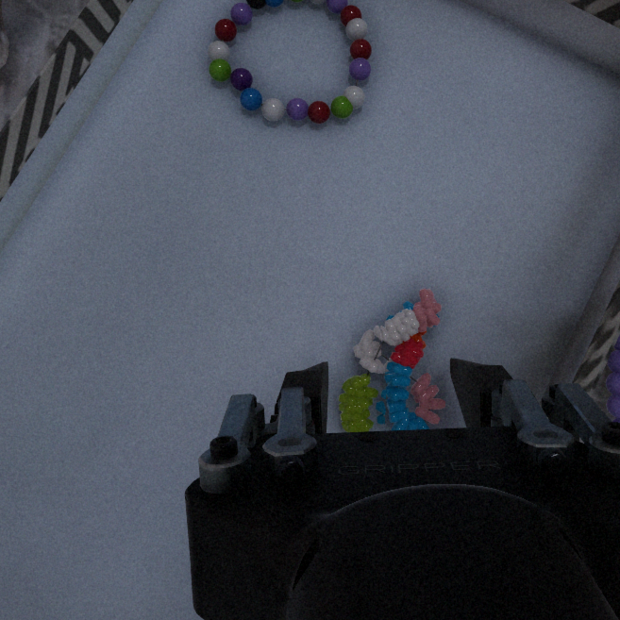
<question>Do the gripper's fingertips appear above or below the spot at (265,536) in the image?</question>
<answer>above</answer>
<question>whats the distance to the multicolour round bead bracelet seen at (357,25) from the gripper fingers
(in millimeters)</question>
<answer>146 millimetres</answer>
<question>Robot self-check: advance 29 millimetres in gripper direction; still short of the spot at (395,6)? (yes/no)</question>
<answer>yes</answer>
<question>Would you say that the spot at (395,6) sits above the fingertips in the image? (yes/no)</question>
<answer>yes</answer>
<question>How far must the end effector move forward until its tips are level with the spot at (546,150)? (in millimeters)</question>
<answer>36 millimetres</answer>
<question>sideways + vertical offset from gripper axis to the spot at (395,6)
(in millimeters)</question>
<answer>5 millimetres to the right, 150 millimetres up</answer>
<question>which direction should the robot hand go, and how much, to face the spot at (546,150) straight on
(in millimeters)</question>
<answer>70 millimetres to the right, 85 millimetres up</answer>
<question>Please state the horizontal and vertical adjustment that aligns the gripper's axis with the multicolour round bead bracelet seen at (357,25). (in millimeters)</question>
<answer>12 millimetres to the left, 139 millimetres up</answer>
